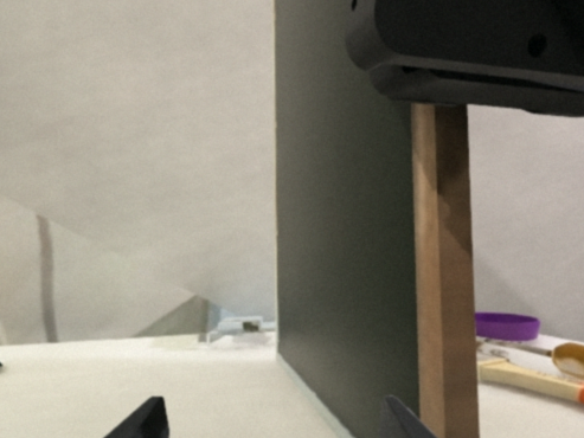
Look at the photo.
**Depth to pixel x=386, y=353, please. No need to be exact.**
0.14 m

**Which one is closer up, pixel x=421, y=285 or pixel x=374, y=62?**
pixel x=374, y=62

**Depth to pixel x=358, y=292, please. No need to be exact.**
0.17 m

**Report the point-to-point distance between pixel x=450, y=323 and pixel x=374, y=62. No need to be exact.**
0.08 m

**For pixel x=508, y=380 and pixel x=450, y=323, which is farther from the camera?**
pixel x=508, y=380

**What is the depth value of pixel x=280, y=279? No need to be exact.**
0.34 m

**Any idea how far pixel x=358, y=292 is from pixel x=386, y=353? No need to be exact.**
0.03 m

